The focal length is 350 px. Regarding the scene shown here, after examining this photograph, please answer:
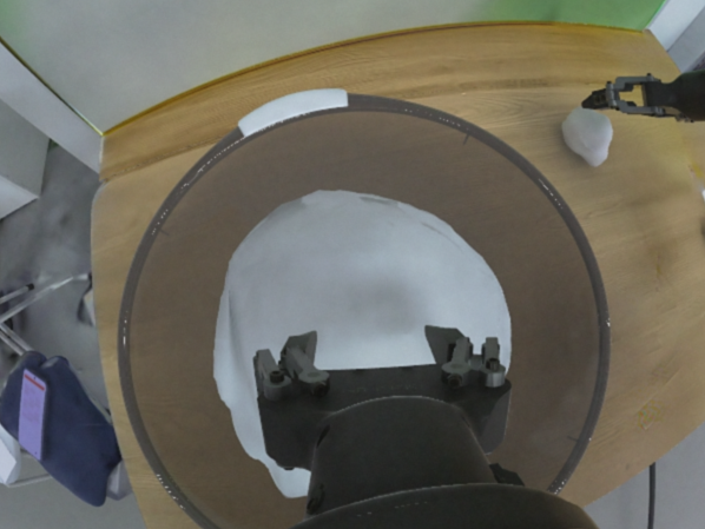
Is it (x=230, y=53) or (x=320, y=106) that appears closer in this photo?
(x=320, y=106)

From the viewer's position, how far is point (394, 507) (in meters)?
0.038

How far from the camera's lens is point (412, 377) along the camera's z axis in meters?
0.128

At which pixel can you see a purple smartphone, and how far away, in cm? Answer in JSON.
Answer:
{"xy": [34, 424], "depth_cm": 37.6}

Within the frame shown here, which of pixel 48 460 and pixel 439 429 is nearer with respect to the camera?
pixel 439 429

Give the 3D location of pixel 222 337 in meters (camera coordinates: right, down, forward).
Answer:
(-0.117, 0.066, 0.295)

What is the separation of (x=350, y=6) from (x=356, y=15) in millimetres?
22

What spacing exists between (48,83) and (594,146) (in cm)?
72.3

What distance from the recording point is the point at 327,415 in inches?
3.95

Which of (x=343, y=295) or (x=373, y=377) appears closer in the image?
(x=373, y=377)

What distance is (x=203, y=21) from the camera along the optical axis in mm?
337

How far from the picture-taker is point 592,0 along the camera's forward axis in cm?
41.5

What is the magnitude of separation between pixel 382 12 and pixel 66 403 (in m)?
0.777

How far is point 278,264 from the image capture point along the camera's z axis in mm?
283

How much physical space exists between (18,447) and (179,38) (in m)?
1.110

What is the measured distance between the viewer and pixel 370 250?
0.262 meters

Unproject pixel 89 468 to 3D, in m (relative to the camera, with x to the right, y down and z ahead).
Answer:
(-0.429, 0.335, 0.387)

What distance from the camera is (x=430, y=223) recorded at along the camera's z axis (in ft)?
1.040
